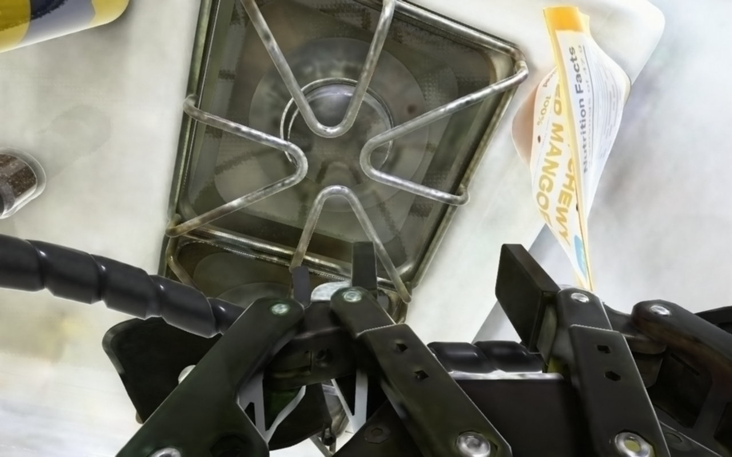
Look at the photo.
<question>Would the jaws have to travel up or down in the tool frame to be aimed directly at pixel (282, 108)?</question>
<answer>up</answer>
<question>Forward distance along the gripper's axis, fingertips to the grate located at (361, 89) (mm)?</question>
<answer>roughly 159 mm</answer>
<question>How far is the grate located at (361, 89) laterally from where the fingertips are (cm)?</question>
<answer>left: 2.0 cm</answer>
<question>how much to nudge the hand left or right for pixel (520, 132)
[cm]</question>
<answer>right: 8.0 cm</answer>
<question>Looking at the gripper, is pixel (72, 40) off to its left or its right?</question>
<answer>left</answer>
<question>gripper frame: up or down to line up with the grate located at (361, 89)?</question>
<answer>up</answer>
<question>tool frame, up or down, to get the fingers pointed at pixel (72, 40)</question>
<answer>up</answer>
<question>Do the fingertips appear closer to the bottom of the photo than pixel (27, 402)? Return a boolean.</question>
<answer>false</answer>
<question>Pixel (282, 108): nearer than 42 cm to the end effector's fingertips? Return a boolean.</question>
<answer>true</answer>
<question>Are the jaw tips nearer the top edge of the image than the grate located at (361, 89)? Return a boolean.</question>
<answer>false</answer>
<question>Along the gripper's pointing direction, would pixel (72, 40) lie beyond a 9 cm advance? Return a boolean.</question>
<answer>true</answer>
